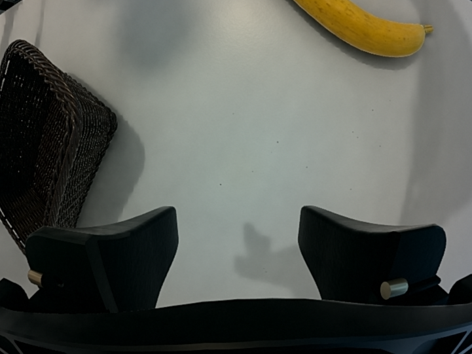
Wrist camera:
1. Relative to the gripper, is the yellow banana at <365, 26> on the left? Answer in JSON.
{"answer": false}
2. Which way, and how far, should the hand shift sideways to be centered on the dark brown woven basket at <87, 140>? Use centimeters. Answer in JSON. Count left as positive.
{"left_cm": 14.5}
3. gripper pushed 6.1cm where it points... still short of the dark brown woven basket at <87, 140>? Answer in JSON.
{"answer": true}
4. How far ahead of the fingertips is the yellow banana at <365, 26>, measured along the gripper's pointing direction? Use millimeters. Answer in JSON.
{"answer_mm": 62}
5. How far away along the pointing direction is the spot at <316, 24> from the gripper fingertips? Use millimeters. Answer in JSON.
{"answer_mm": 103}
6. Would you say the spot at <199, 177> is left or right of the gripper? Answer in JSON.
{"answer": "left"}
